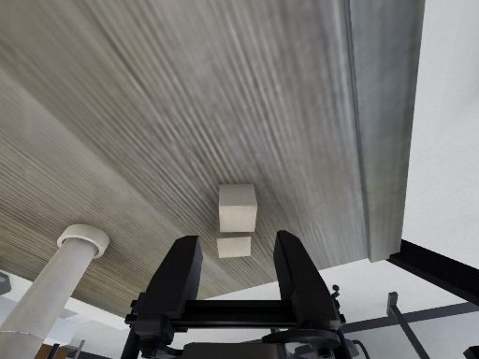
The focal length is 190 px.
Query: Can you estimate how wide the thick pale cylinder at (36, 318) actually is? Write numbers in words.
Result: Thirty millimetres
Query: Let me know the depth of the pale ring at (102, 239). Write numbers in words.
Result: One hundred ninety-six millimetres
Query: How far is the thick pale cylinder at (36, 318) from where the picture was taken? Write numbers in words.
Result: One hundred thirty-seven millimetres
